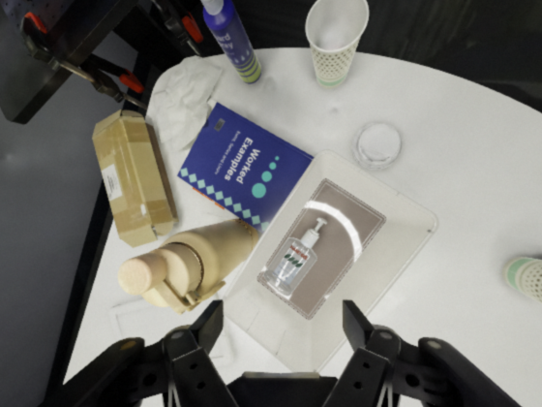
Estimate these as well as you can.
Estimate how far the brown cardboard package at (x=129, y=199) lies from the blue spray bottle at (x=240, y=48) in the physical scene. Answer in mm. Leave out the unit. 391
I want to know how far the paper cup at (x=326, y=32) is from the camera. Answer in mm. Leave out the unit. 323
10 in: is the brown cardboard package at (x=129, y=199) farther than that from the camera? yep
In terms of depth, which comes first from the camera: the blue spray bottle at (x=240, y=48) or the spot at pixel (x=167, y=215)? blue spray bottle at (x=240, y=48)
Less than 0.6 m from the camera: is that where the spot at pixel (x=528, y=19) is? nope
